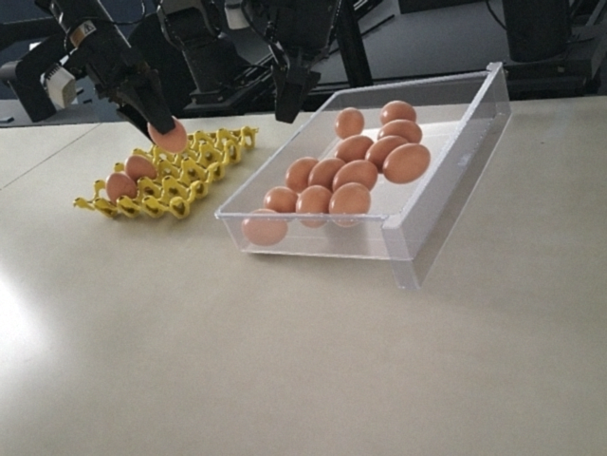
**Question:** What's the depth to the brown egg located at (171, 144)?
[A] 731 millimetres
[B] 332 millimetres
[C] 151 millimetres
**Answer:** A

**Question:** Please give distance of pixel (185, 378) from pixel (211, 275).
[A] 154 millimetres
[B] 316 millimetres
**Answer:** A

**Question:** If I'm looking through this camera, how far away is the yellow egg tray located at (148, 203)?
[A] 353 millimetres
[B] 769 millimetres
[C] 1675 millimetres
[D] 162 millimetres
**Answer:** B

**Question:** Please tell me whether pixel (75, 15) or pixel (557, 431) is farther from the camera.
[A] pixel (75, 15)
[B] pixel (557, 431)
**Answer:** A

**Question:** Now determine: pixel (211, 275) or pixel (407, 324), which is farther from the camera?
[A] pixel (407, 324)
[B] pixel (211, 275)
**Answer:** B

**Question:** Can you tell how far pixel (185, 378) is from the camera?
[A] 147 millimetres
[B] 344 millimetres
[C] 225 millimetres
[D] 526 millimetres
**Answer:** D

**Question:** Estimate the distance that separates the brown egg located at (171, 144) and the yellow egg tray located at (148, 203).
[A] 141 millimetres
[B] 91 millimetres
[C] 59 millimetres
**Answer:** B

